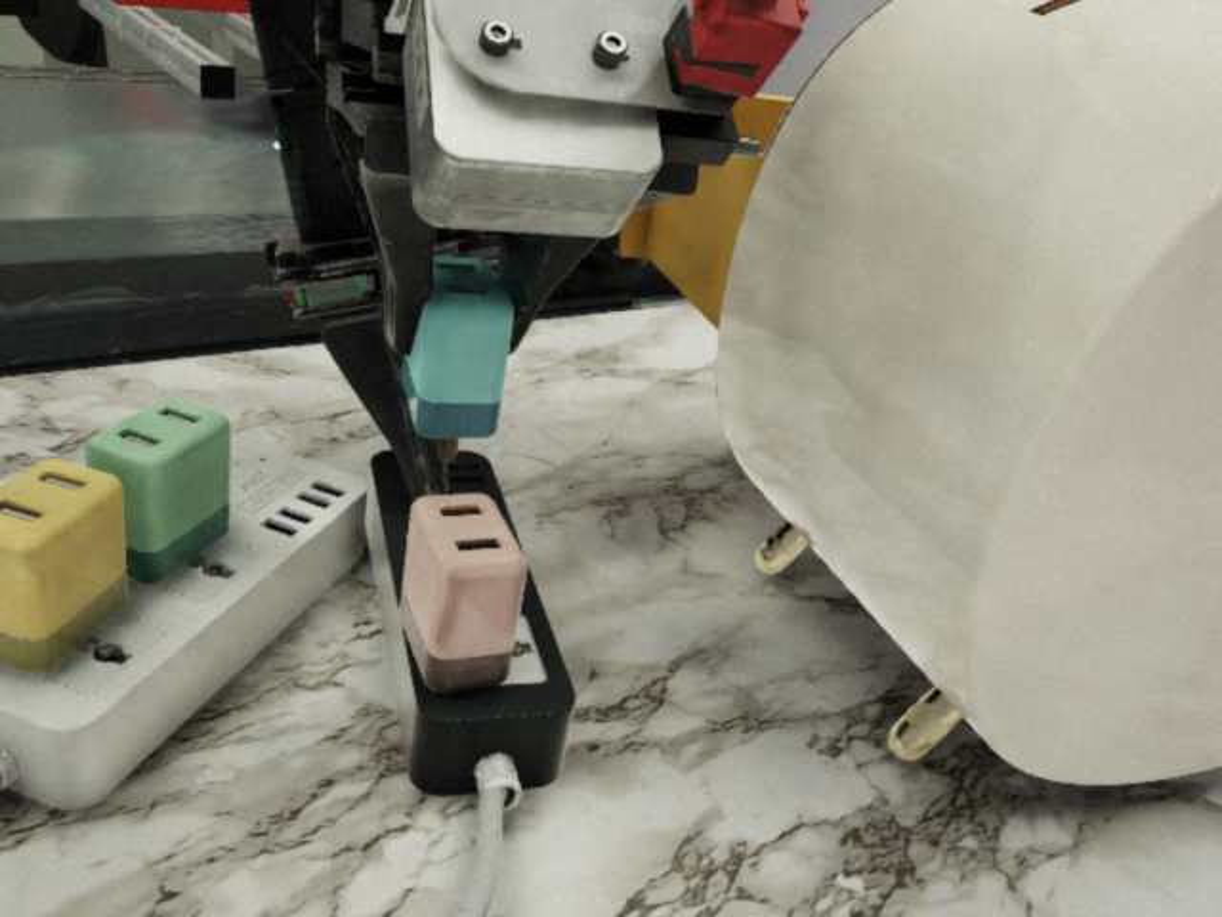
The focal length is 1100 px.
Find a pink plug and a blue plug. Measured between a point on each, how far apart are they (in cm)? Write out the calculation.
Pink plug: pixel (449, 579), depth ≈ 30.6 cm
Blue plug: pixel (472, 295), depth ≈ 32.7 cm
Difference across the image ≈ 8.2 cm
Depth difference = 32.7 - 30.6 = 2.1 cm
Total distance = sqrt(difference across the image^2 + depth difference^2) = sqrt(8.2^2 + 2.1^2) = 8.5 cm
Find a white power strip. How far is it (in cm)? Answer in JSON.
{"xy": [165, 656], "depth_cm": 32.2}
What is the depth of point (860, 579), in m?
0.363
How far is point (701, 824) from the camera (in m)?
0.343
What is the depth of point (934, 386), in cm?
30.4
